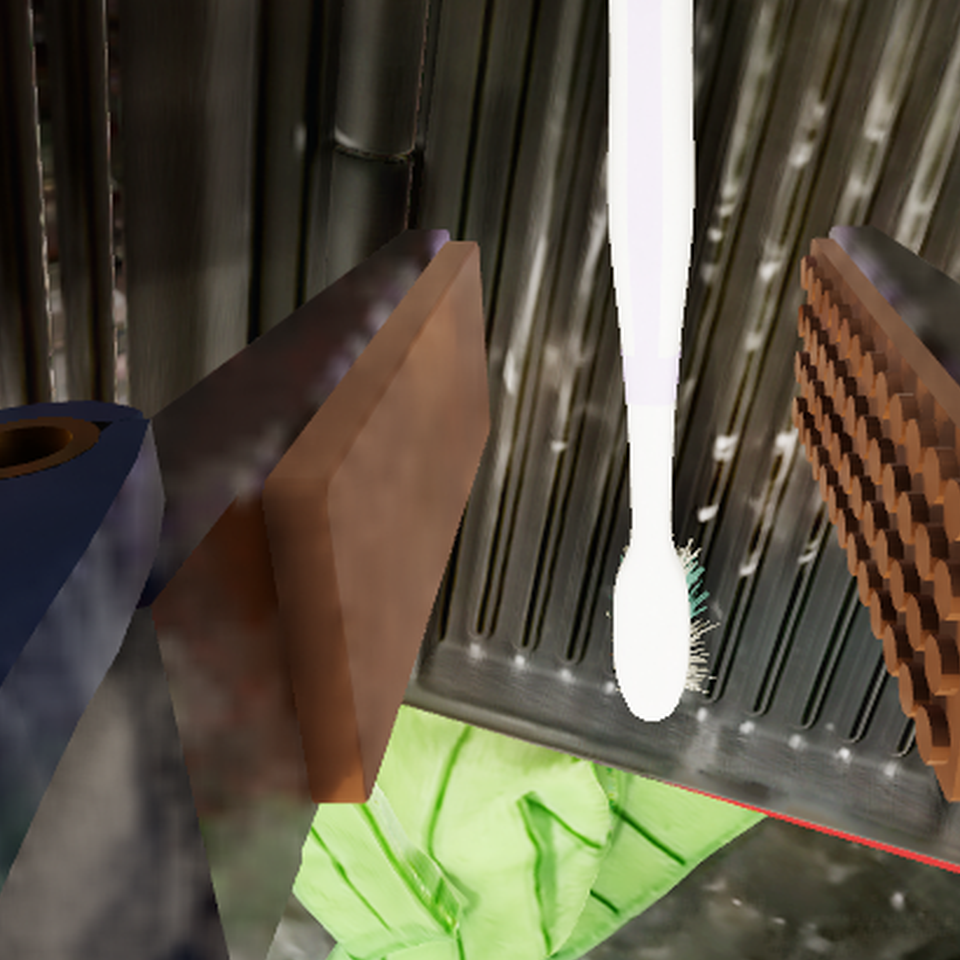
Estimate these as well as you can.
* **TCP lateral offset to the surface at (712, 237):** 1.2 cm to the right
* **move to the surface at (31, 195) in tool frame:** 6.8 cm to the left, 1.1 cm up, 1.7 cm forward
